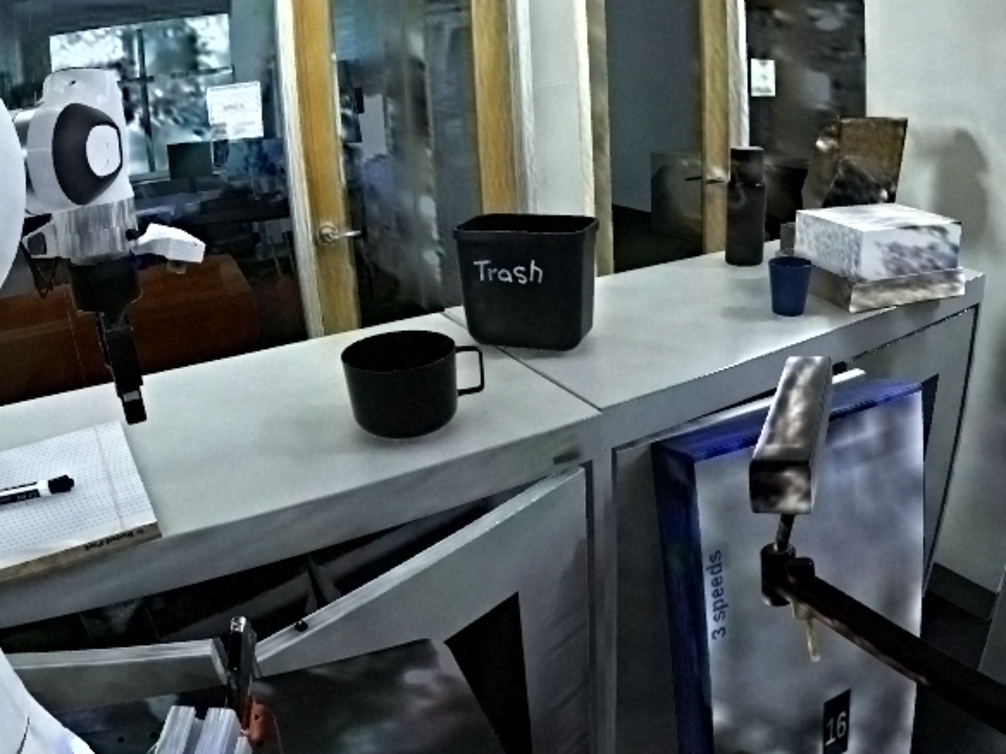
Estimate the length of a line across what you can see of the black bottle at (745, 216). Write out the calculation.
Actual size ≈ 22.9 cm
Opposite edges: (743, 266), (748, 146)
Apparent size = √((748 - 743)² + (266 - 146)²) = 120 px
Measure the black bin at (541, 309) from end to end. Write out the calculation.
Actual size ≈ 18.4 cm
Opposite edges: (460, 279), (593, 284)
Apparent size = √((593 - 460)² + (284 - 279)²) = 133 px
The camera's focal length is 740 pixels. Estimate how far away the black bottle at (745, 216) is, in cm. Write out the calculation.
Depth = focal length · actual size / apparent size = 740 · 22.9 / 120 = 141.2 cm
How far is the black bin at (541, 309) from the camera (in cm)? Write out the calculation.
Depth = focal length · actual size / apparent size = 740 · 18.4 / 133 = 102.4 cm
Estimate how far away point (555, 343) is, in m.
0.990
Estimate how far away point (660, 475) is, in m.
0.866
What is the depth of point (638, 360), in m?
0.963
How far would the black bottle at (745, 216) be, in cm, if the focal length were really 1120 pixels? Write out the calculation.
Depth = focal length · actual size / apparent size = 1120 · 22.9 / 120 = 213.7 cm
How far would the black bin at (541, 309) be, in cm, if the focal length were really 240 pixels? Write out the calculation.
Depth = focal length · actual size / apparent size = 240 · 18.4 / 133 = 33.2 cm
